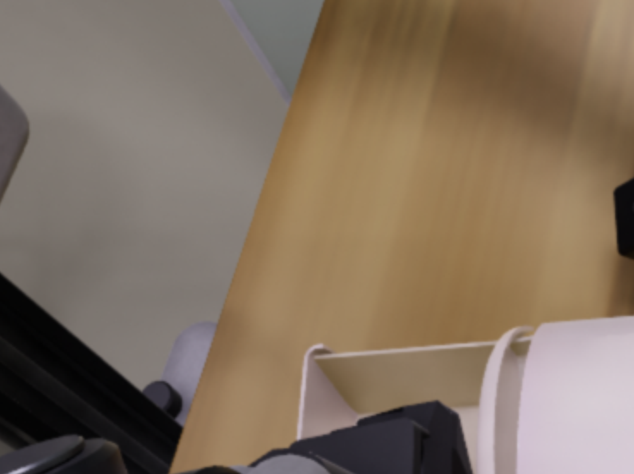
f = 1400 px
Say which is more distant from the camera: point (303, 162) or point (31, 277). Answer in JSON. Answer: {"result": "point (31, 277)"}
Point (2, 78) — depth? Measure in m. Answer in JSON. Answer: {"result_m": 2.14}
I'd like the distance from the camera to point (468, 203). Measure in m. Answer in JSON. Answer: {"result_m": 0.88}
